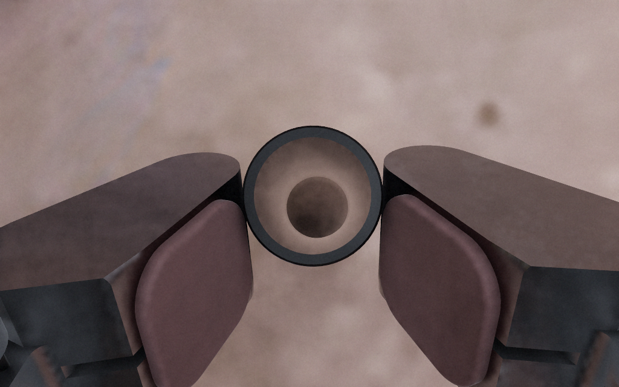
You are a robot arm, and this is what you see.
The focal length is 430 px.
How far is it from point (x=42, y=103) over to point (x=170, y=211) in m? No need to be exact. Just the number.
0.19

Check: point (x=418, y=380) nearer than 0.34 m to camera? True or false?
true

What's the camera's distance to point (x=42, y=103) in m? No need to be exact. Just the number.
0.22

